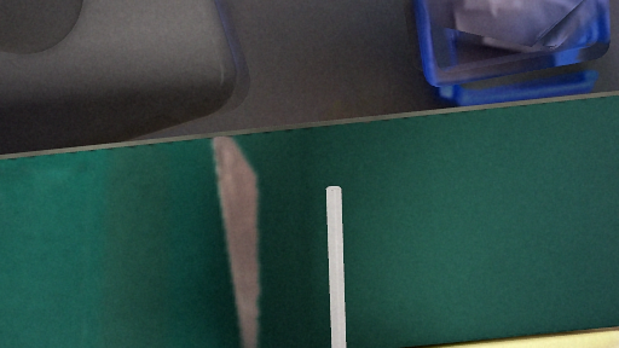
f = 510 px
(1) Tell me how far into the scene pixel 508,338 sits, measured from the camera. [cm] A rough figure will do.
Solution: Roughly 24 centimetres from the viewpoint.
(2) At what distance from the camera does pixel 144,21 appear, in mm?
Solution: Looks like 670 millimetres.
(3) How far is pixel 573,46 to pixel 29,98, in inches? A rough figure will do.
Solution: Roughly 32 inches.
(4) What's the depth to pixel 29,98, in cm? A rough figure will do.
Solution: Its depth is about 68 centimetres.
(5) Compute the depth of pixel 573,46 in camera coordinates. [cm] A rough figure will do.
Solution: The depth is 79 centimetres.
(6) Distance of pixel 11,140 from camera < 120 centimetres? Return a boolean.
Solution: true
